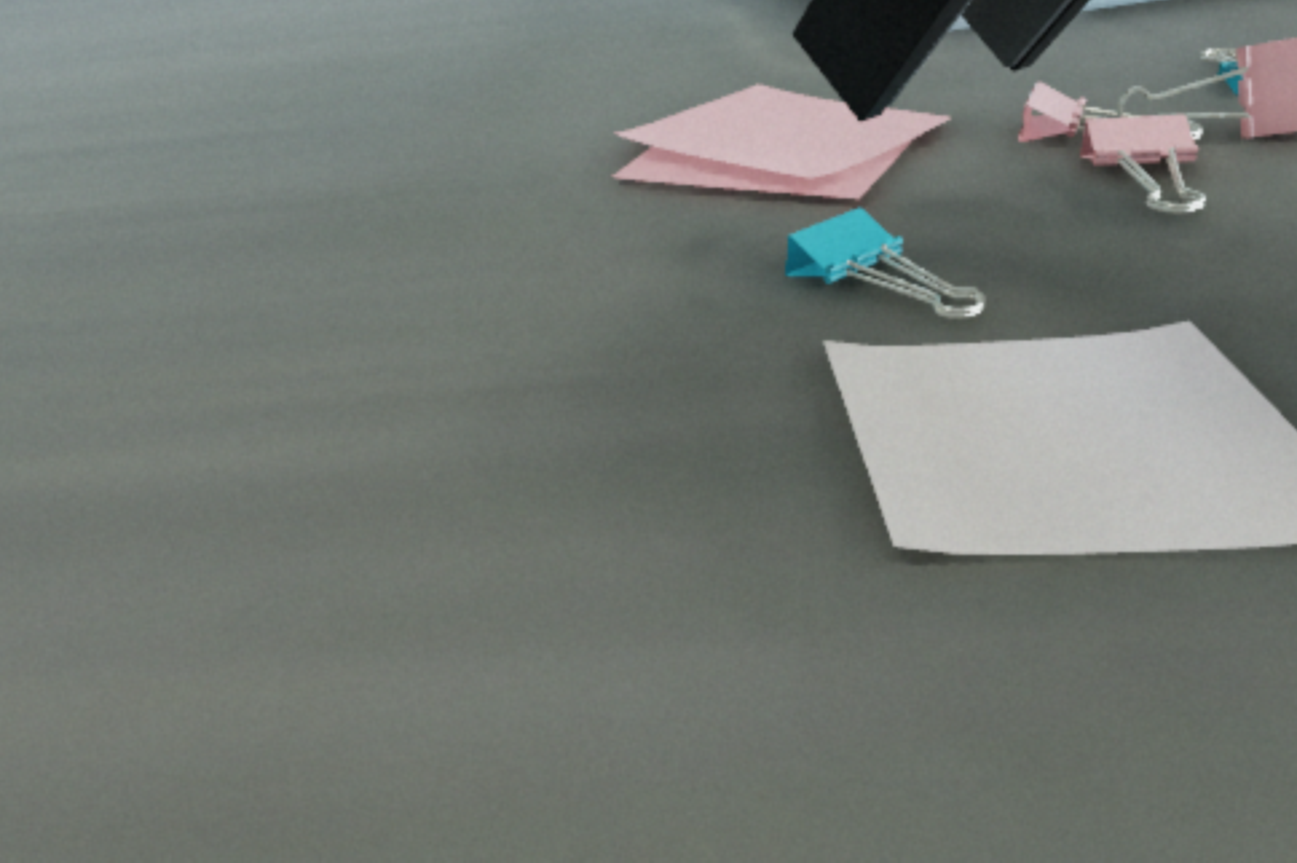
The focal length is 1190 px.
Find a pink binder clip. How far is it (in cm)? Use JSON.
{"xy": [1148, 135], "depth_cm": 32.4}
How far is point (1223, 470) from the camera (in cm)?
19.8
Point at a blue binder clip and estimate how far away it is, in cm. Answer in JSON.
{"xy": [845, 245], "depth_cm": 28.1}
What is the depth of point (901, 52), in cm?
25.6
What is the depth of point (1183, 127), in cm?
32.3
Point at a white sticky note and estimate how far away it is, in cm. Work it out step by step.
Location: (1113, 414)
Endpoints: (863, 453), (1296, 430)
Apparent size = sqrt((1296 - 863)^2 + (453 - 430)^2) = 434 px
True size: about 7.2 cm
Depth = focal length * true size / apparent size = 1190 * 7.2 / 434 = 19.7 cm
